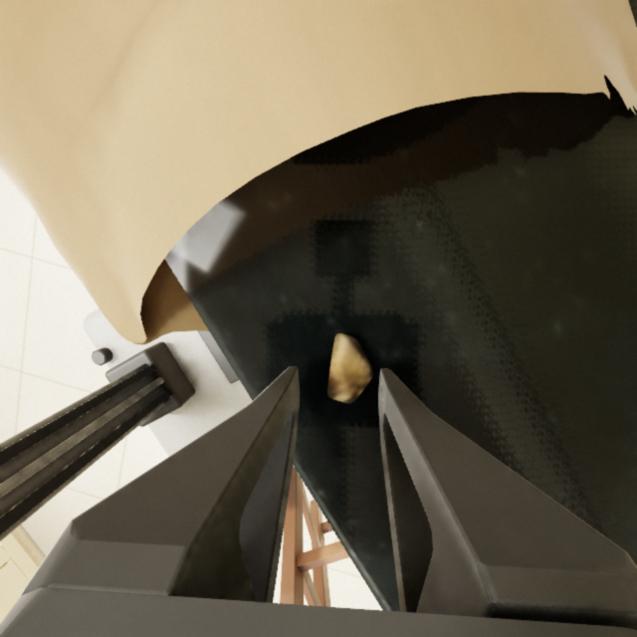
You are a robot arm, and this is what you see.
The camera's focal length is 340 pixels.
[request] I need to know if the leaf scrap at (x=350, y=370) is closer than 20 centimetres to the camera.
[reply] yep
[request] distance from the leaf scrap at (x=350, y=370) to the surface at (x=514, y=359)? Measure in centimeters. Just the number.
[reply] 5.8
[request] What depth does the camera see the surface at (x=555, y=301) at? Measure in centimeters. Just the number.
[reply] 11.4
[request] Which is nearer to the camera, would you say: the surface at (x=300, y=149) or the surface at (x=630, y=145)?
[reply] surface at (x=300, y=149)
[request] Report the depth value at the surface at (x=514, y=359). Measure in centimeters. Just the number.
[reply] 11.9
